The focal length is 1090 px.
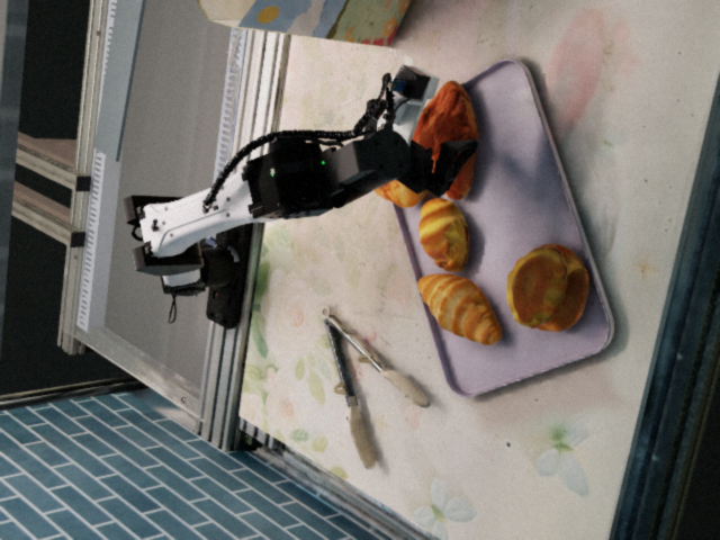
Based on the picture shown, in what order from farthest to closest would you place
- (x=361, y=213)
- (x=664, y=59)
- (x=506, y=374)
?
(x=361, y=213) > (x=506, y=374) > (x=664, y=59)

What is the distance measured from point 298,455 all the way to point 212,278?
30.9 centimetres

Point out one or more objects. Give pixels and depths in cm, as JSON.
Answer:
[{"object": "striped golden croissant", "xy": [457, 296], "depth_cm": 138.2}, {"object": "yellow brown bread", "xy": [528, 281], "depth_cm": 127.2}]

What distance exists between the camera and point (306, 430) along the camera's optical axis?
1672 mm

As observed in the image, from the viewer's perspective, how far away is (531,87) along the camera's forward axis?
131.2cm

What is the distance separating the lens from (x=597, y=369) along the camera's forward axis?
1.288 metres

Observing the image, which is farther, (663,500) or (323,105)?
(323,105)

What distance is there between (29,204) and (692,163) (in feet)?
4.857

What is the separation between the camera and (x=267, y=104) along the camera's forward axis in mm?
1692

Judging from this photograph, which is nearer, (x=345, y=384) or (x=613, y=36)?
(x=613, y=36)

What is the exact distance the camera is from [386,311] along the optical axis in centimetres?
153.2

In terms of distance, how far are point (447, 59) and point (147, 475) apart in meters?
0.784

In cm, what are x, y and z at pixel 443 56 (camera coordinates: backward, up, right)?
(-142.7, 27.9, 11.0)

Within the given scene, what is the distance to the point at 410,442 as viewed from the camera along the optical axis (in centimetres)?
151.6

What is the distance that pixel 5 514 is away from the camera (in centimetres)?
150.3

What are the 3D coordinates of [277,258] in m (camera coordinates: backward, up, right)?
(-1.696, 0.018, -0.129)

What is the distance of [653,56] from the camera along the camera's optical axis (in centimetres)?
121.0

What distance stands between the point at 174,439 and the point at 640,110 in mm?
992
